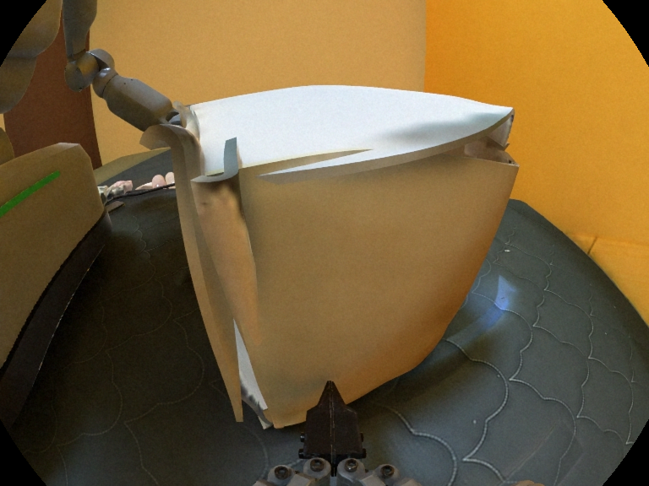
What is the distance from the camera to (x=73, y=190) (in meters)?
0.259

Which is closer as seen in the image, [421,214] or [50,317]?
[421,214]

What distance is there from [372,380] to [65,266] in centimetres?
41.9

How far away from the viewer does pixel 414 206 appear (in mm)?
89

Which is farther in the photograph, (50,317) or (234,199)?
(50,317)

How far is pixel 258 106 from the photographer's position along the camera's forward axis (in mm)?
95

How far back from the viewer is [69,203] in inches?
9.85

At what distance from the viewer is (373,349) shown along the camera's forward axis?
0.449 ft

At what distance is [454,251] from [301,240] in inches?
3.09

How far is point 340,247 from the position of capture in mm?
83

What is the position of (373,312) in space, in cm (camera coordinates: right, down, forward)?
(2.2, 3.1, 10.9)

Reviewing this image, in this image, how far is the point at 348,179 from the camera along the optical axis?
74 mm

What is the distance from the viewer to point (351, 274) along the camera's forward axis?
0.091 metres

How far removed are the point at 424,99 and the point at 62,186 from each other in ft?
1.517

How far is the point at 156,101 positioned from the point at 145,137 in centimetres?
60.2

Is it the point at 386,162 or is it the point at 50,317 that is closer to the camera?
the point at 386,162

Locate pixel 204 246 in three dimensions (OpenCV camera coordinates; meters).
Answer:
(-0.037, 0.001, 0.072)
